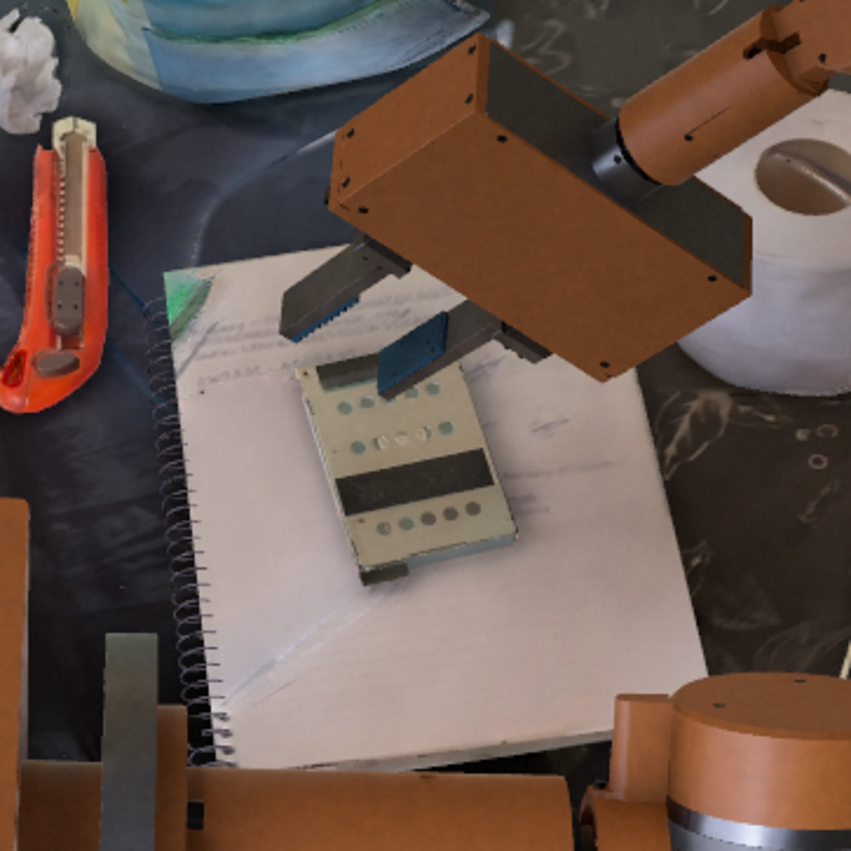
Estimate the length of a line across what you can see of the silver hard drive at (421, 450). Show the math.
Physical span ≈ 7.4 cm
Opposite edges: (328, 480), (482, 431)
Span in the image = √((482 - 328)² + (480 - 431)²) = 162 px
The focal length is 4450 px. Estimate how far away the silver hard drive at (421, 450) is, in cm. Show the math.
Depth = focal length · physical span / span in the image = 4450 · 7.4 / 162 = 203.3 cm
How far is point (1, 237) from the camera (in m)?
2.112
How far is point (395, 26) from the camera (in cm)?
214.2
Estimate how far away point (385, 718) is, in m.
1.932
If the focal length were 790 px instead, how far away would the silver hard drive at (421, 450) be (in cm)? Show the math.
Depth = focal length · physical span / span in the image = 790 · 7.4 / 162 = 36.1 cm
